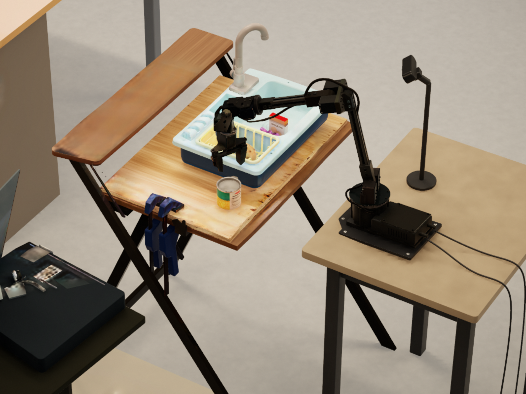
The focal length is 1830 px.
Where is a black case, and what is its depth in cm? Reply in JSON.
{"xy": [56, 310], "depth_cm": 429.6}
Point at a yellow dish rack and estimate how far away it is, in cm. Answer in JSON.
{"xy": [277, 139], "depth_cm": 458.8}
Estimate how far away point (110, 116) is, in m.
4.67
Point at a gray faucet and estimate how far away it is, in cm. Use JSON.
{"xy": [238, 66], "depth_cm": 473.4}
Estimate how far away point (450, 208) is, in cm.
454.1
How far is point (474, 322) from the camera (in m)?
4.23
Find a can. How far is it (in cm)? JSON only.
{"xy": [231, 203], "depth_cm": 449.8}
